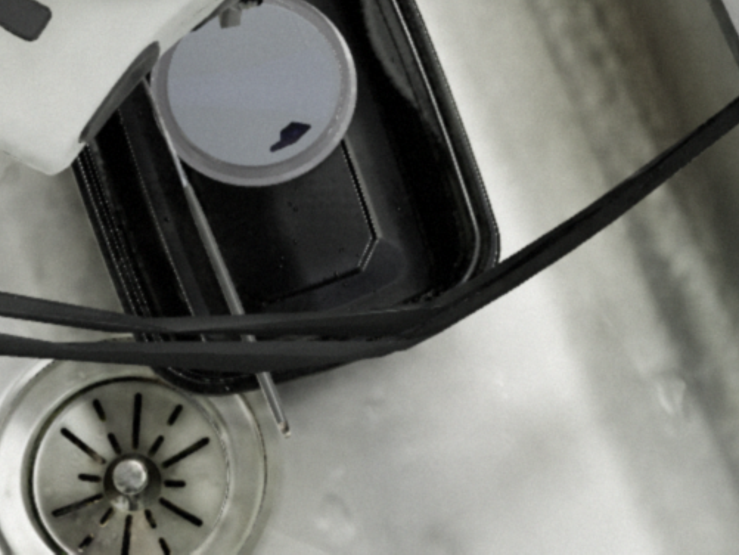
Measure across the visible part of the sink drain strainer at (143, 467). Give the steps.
Physical size: about 8.3 cm
Edges: (32, 467), (228, 467)
Apparent size = 228 - 32 = 196 px
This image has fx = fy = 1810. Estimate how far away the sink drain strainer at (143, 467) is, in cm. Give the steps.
Distance = focal length * physical size / apparent size = 1810 * 8.3 / 196 = 76.6 cm
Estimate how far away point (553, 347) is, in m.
0.783
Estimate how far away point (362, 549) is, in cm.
75.6
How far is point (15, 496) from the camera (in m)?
0.757
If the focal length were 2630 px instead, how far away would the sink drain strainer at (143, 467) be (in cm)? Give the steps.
Distance = focal length * physical size / apparent size = 2630 * 8.3 / 196 = 111.4 cm
